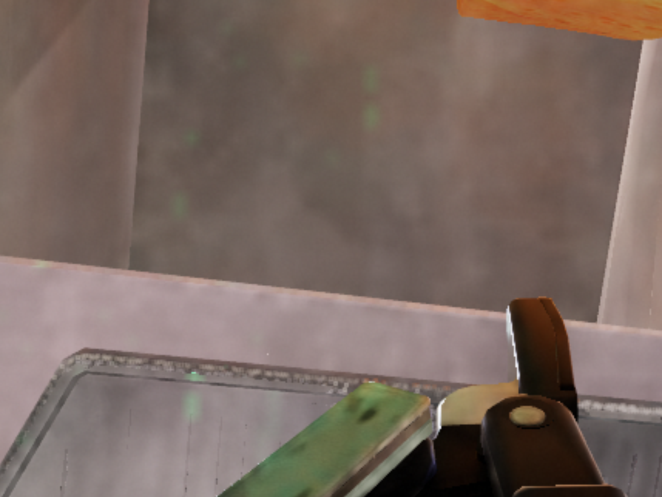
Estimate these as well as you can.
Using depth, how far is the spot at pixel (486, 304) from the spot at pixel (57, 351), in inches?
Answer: 12.8 in.
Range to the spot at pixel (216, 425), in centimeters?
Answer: 22.1 cm.
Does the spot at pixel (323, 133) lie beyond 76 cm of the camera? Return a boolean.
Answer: False
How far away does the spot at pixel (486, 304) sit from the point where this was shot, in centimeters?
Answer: 51.6 cm.
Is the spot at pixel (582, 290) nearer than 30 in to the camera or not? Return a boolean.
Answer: True
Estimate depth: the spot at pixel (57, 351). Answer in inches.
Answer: 8.7 in.
